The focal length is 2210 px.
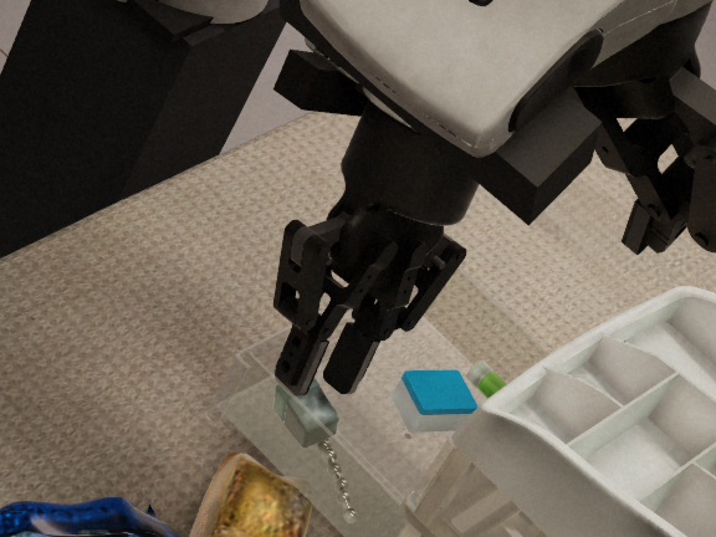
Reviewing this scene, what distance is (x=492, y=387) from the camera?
4.469 ft

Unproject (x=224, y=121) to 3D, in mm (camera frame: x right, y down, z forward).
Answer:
(-109, -120, 1799)

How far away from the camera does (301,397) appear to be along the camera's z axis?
1262 mm

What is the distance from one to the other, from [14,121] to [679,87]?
1190 mm

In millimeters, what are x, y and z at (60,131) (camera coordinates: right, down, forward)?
(-235, -108, 1740)

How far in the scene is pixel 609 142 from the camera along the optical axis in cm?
65.6

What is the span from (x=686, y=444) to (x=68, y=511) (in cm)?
34.0

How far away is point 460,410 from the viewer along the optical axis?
1.32 metres

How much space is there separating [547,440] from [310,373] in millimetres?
180

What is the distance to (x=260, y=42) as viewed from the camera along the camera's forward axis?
174.2cm

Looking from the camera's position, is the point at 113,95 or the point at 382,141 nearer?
the point at 382,141

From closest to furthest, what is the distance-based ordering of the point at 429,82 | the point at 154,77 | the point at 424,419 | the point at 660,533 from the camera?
the point at 429,82, the point at 660,533, the point at 424,419, the point at 154,77

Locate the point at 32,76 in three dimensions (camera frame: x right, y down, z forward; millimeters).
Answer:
(-255, -151, 1735)

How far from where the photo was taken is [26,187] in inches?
70.17

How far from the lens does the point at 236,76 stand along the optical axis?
1.75 m

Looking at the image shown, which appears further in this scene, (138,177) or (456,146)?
(138,177)

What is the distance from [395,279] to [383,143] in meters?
0.09

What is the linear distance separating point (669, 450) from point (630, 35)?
2.213 ft

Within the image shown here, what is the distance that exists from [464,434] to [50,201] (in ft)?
2.34

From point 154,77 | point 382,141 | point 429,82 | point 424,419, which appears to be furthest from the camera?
point 154,77

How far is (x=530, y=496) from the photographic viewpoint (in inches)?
44.38

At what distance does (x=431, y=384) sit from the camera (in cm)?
132.5

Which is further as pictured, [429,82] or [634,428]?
[634,428]
